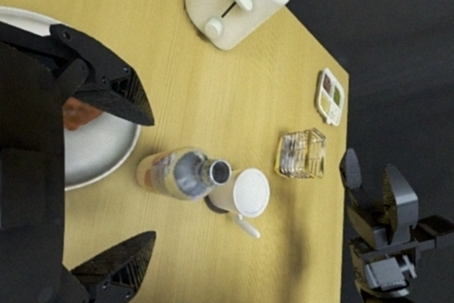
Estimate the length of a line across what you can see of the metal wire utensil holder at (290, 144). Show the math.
True span ≈ 12.3 cm
Edges: (276, 150), (324, 155)
Span in pixels = sqrt((324 - 276)^2 + (155 - 150)^2) = 48 px
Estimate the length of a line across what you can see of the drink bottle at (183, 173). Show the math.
True span ≈ 6.1 cm
Edges: (183, 146), (183, 201)
Span in pixels = 201 - 146 = 55 px
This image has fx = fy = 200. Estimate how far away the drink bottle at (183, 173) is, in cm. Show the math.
Depth = focal length * true span / span in pixels = 200 * 6.1 / 55 = 22.2 cm
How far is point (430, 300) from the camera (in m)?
1.037
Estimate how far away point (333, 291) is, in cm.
70.7
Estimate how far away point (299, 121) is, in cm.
62.1
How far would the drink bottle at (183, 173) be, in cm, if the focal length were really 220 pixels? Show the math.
Depth = focal length * true span / span in pixels = 220 * 6.1 / 55 = 24.4 cm
